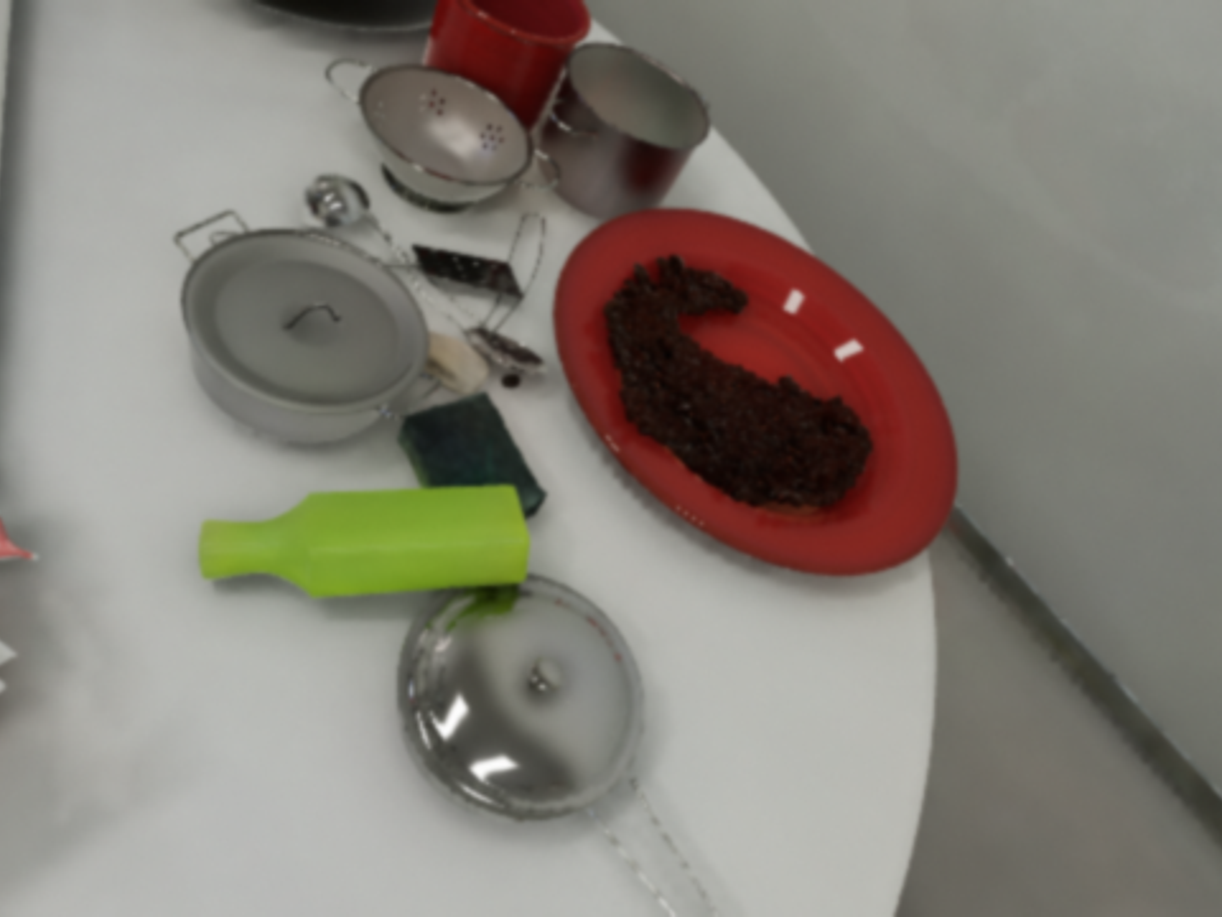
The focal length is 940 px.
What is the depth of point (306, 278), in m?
0.413
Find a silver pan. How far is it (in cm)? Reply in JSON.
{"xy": [428, 773], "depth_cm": 33.6}
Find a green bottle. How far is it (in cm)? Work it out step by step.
Pixel: (288, 548)
Edge pixels: (199, 549), (529, 536)
Span in the image = √((529 - 199)² + (549 - 536)²) = 330 px
Actual span ≈ 12.0 cm
Depth = focal length × actual span / span in the image = 940 × 12.0 / 330 = 34.2 cm
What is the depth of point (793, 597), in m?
0.478
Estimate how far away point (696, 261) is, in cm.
58.3
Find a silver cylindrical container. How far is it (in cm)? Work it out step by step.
Pixel: (612, 90)
Edge pixels: (550, 102), (682, 168)
Span in the image = √((682 - 550)² + (168 - 102)²) = 148 px
Actual span ≈ 8.9 cm
Depth = focal length × actual span / span in the image = 940 × 8.9 / 148 = 56.5 cm
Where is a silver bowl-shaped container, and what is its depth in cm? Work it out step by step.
Pixel: (406, 131)
Edge pixels: (382, 173), (488, 89)
Span in the image = √((488 - 382)² + (173 - 89)²) = 135 px
Actual span ≈ 8.1 cm
Depth = focal length × actual span / span in the image = 940 × 8.1 / 135 = 56.4 cm
